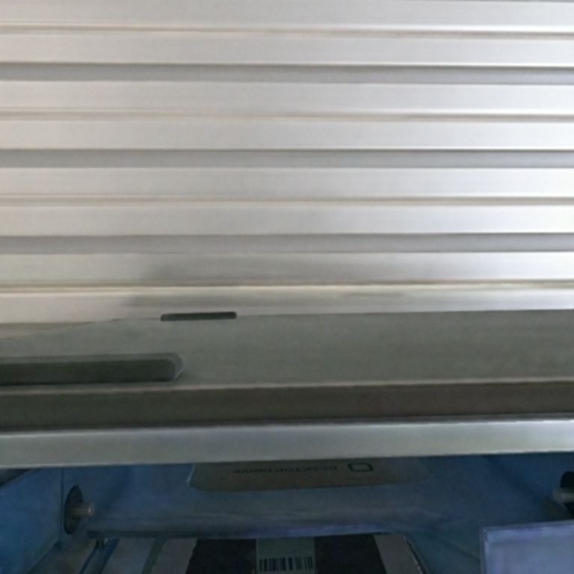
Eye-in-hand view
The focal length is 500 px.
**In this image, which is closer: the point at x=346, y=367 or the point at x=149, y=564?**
point at x=346, y=367

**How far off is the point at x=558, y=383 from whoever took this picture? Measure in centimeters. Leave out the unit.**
5.9

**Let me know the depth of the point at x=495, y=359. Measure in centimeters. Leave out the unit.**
7.8

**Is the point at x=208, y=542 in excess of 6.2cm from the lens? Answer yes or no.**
yes

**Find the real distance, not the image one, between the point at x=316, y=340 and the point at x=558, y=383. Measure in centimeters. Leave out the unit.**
5.8

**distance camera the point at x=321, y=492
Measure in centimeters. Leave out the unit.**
12.7

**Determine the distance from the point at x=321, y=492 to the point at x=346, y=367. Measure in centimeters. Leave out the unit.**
6.8

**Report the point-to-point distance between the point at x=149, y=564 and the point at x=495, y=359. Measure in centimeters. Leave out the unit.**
8.8

